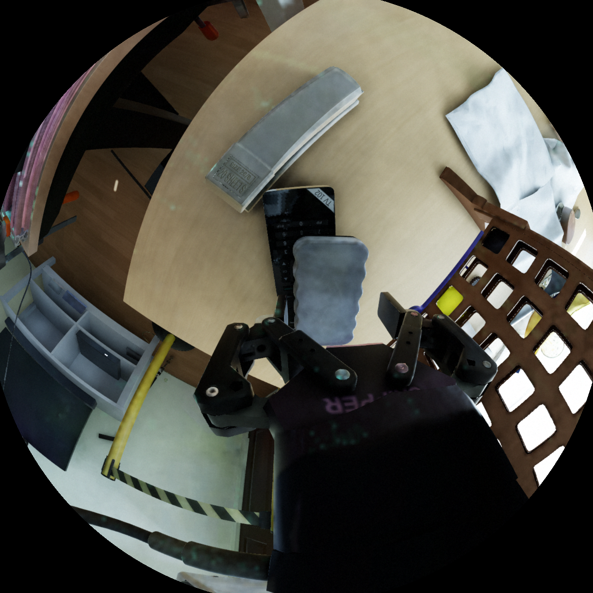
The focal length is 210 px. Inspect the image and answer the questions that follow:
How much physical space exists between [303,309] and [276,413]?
116 mm

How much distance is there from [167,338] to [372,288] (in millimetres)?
1312

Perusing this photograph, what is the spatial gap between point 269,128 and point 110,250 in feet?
4.570

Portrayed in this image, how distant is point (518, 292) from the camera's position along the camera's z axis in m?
0.089

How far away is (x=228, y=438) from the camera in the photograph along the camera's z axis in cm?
148.6

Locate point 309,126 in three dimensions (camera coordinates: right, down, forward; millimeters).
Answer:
(8, -103, 100)

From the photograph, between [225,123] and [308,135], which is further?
[225,123]

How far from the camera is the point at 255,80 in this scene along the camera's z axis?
0.108 metres

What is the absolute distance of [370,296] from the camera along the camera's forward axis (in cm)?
22.6

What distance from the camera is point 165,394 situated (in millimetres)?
1399

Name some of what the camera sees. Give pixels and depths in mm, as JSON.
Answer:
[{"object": "silver stapler", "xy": [268, 142], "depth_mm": 102}, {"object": "blue-grey eraser", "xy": [329, 302], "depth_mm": 175}, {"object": "white napkin", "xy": [492, 163], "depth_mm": 124}, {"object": "brown game rack", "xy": [518, 236], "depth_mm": 94}]

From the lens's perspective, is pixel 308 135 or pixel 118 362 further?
pixel 118 362

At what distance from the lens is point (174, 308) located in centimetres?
23.4

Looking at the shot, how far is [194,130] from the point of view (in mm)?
130

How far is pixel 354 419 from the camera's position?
0.043 meters

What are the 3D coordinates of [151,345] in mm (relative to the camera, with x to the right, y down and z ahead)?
(-1004, 342, 1210)

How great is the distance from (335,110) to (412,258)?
162 mm

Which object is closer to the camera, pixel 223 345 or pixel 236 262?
pixel 223 345
